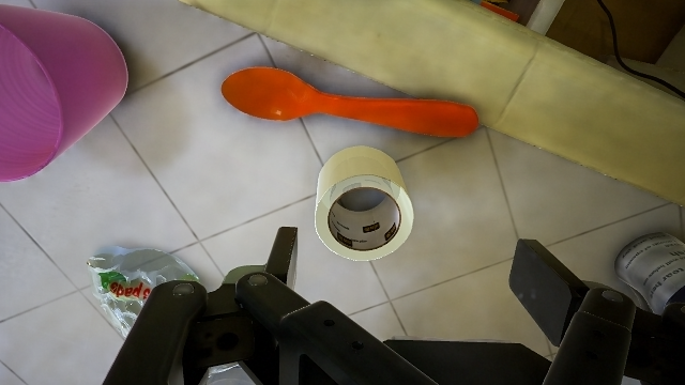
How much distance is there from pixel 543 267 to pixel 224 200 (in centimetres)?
21.0

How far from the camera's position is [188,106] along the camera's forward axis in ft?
0.837

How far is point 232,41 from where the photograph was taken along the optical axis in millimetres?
239

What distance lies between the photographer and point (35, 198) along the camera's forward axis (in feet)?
0.919

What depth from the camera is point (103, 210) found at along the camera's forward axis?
28.5 centimetres

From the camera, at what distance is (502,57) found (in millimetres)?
237

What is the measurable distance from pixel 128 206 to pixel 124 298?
0.070 meters

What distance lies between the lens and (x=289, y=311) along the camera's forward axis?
98 mm

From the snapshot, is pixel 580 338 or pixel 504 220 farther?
pixel 504 220

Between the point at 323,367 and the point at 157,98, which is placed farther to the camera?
the point at 157,98

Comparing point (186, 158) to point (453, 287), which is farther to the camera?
point (453, 287)

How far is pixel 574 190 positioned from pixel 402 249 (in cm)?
12.7

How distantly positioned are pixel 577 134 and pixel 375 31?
14.8 cm

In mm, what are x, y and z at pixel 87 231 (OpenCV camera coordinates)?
(-183, 28, 292)

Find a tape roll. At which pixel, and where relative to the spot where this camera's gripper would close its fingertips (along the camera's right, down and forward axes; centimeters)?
[378, 225], offset (-0.1, 0.1, 9.5)

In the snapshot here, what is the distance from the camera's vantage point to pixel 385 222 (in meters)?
0.262

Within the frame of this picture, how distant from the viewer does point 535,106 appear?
0.256 meters

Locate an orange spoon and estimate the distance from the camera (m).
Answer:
(292, 99), 0.250 m

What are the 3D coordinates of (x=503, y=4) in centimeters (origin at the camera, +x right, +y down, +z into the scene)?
(16.2, -18.9, 41.0)
